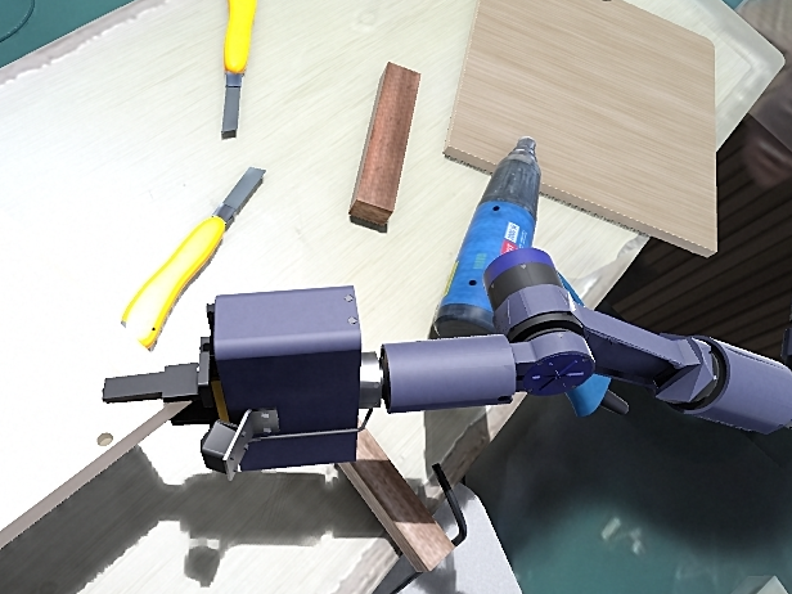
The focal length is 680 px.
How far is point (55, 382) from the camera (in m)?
0.44
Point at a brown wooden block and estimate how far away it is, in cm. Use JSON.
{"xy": [387, 499], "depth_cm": 56.8}
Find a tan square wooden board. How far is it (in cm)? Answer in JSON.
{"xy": [598, 131], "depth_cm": 82.5}
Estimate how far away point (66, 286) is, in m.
0.49
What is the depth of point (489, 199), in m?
0.69
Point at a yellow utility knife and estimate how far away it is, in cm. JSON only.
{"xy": [239, 9], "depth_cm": 74.6}
